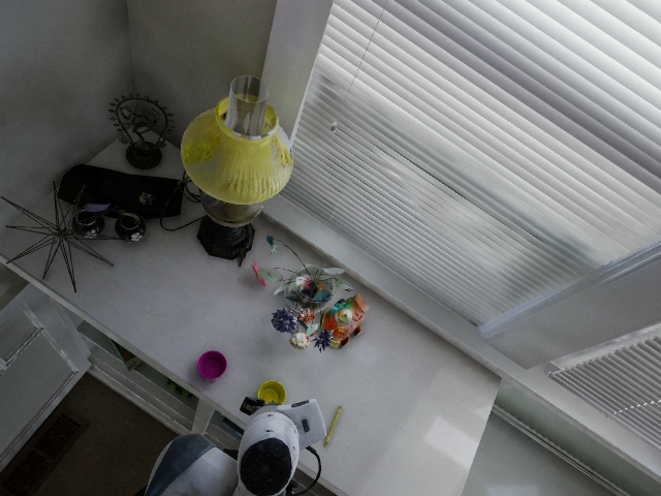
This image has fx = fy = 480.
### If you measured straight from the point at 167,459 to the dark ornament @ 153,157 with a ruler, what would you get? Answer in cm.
78.8 centimetres

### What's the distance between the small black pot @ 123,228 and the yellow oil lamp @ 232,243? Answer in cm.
24.2 centimetres

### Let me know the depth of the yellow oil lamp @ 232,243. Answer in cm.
114.9 centimetres

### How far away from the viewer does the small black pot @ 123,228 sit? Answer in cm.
106.6 centimetres

